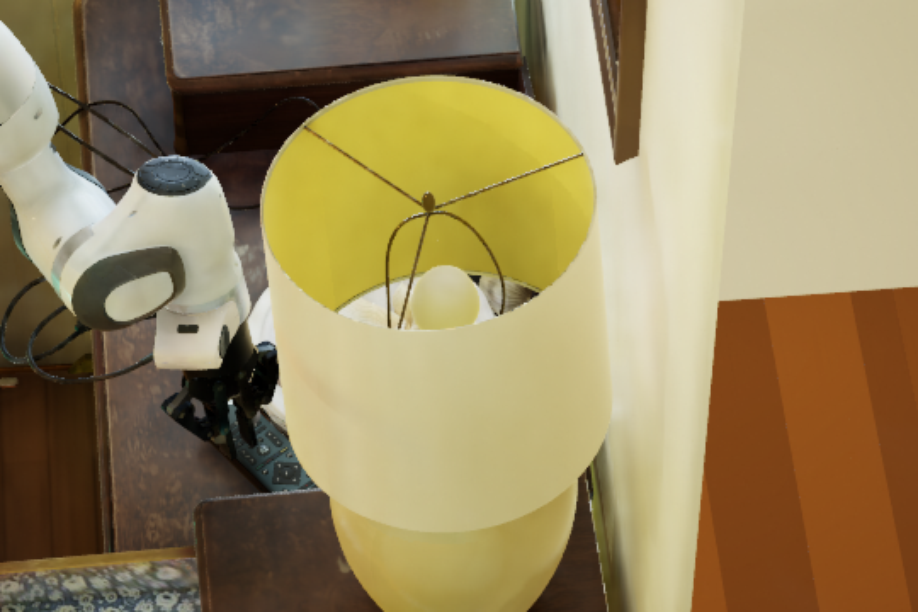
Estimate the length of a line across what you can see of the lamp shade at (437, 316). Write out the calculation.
True size ~ 39.3 cm
Opposite edges: (418, 76), (455, 531)
Size in pixels = sqrt((455 - 418)**2 + (531 - 76)**2) = 457 px
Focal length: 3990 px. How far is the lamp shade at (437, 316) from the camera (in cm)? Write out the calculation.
Depth = focal length * true size / size in pixels = 3990 * 39.3 / 457 = 343.1 cm
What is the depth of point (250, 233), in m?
4.191
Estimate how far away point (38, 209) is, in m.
3.780
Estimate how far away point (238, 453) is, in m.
3.987
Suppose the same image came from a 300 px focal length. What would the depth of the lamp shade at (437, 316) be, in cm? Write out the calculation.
Depth = focal length * true size / size in pixels = 300 * 39.3 / 457 = 25.8 cm
